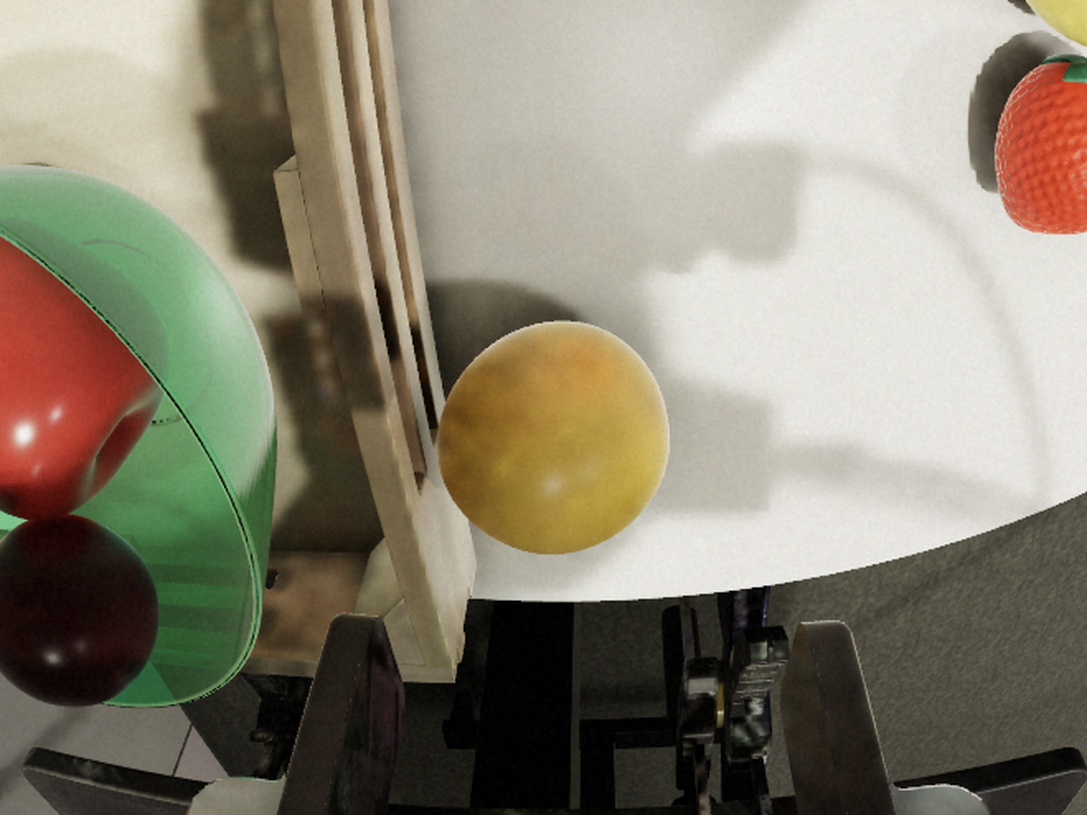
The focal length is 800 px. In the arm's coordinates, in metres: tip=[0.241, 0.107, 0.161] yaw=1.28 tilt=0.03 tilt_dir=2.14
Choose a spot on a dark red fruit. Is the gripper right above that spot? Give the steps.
Dark red fruit: pixel (78, 635)
Where the gripper would land: (594, 290)
Error right in the image: about -0.125 m
Error up in the image: about -0.043 m
Image right, in the arm's axes = (cos(yaw), sin(yaw)) = (cos(1.28), sin(1.28)) = (0.287, 0.958)
Image up, in the arm's axes = (-sin(yaw), cos(yaw)) = (-0.958, 0.287)
Move = error right * image right + error up * image up = -0.125 * (0.287, 0.958) + (-0.043) * (-0.958, 0.287) = (0.005, -0.132) m
Goal = tip + move = (0.241, 0.107) + (0.005, -0.132) = (0.246, -0.025) m
Distance to move = sqrt(0.005^2 + (-0.132)^2) = 0.132 m
Lined up (within 0.02 m)? 0.132 >= 0.02, so no
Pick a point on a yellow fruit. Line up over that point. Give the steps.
Yellow fruit: pixel (531, 428)
Where the gripper would land: (594, 290)
Error right in the image: about -0.014 m
Error up in the image: about -0.009 m
Image right, in the arm's axes = (cos(yaw), sin(yaw)) = (cos(1.28), sin(1.28)) = (0.287, 0.958)
Image up, in the arm's axes = (-sin(yaw), cos(yaw)) = (-0.958, 0.287)
Move = error right * image right + error up * image up = -0.014 * (0.287, 0.958) + (-0.009) * (-0.958, 0.287) = (0.005, -0.016) m
Goal = tip + move = (0.241, 0.107) + (0.005, -0.016) = (0.246, 0.091) m
Distance to move = sqrt(0.005^2 + (-0.016)^2) = 0.017 m
Already lined up (within 0.02 m)? 0.017 < 0.02, so yes
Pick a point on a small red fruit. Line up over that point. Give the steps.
Small red fruit: pixel (1048, 147)
Where the gripper would land: (594, 290)
Error right in the image: about 0.105 m
Error up in the image: about 0.053 m
Image right, in the arm's axes = (cos(yaw), sin(yaw)) = (cos(1.28), sin(1.28)) = (0.287, 0.958)
Image up, in the arm's axes = (-sin(yaw), cos(yaw)) = (-0.958, 0.287)
Move = error right * image right + error up * image up = 0.105 * (0.287, 0.958) + 0.053 * (-0.958, 0.287) = (-0.021, 0.116) m
Goal = tip + move = (0.241, 0.107) + (-0.021, 0.116) = (0.220, 0.223) m
Distance to move = sqrt((-0.021)^2 + 0.116^2) = 0.118 m
Already lined up (within 0.02 m)? 0.118 >= 0.02, so no
